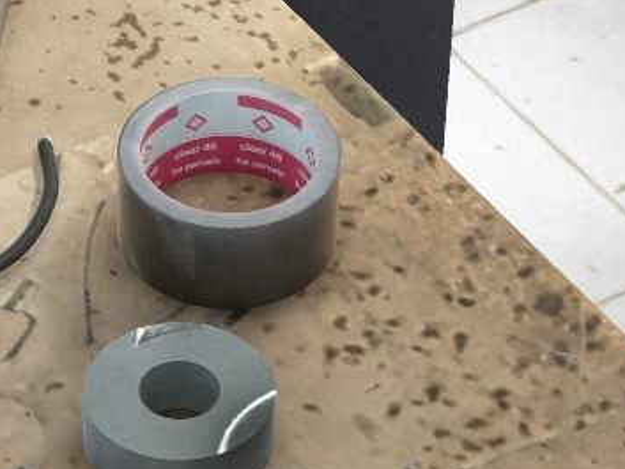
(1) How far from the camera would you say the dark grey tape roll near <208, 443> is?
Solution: ~1.57 metres.
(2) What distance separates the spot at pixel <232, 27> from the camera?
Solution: ~1.81 metres.
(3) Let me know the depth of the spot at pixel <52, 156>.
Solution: ~1.73 metres.
